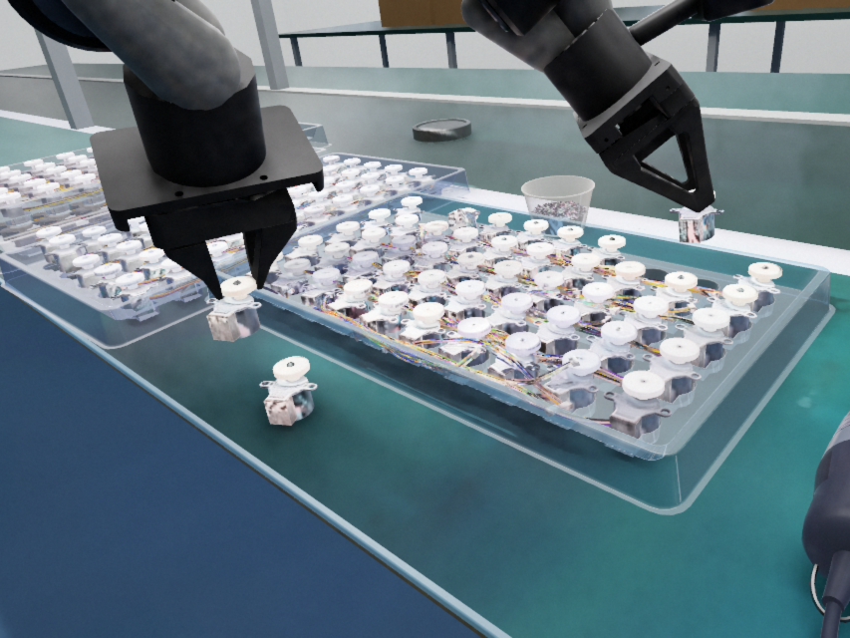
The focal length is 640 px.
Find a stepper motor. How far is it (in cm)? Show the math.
Location: (232, 312)
Edge pixels: (227, 280), (240, 338)
Apparent span = √((240 − 227)² + (338 − 280)²) = 59 px
Physical span ≈ 3.8 cm
Depth = focal length × physical span ÷ apparent span = 640 × 3.8 ÷ 59 = 41.2 cm
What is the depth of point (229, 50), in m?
0.276
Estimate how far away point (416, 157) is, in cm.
100.8
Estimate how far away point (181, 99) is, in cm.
27.1
